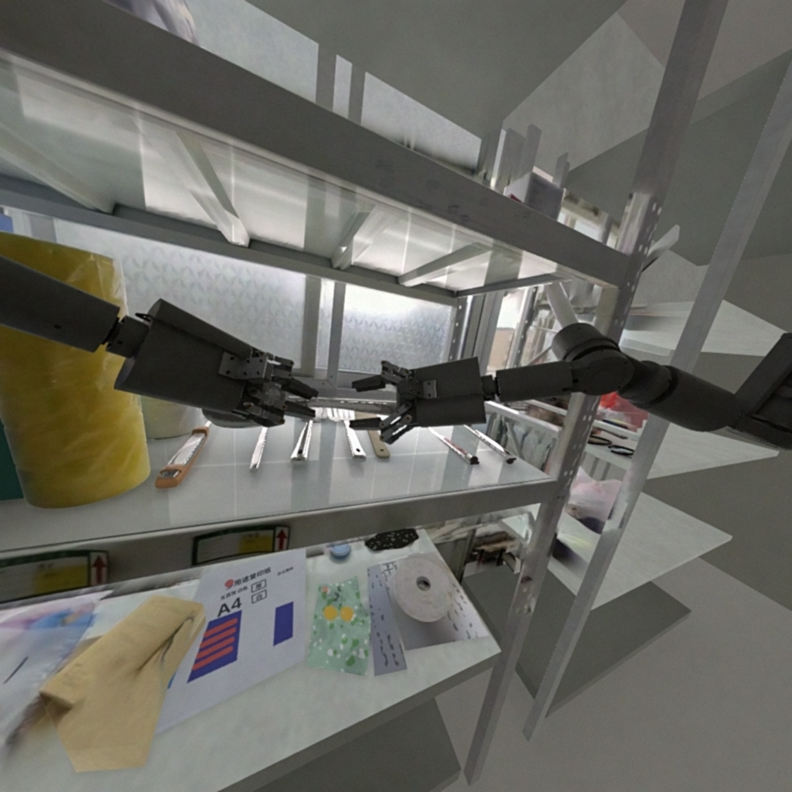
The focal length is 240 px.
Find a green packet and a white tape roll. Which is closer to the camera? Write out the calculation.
Green packet: at (340, 633), depth ≈ 58.2 cm
White tape roll: at (432, 579), depth ≈ 72.9 cm
Comparison: 58.2 < 72.9
Closer: green packet
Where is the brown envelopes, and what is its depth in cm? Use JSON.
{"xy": [111, 698], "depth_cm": 40.2}
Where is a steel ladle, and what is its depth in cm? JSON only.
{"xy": [186, 453], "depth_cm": 36.3}
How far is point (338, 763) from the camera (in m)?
0.692
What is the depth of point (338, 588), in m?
0.680
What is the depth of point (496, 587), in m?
1.281
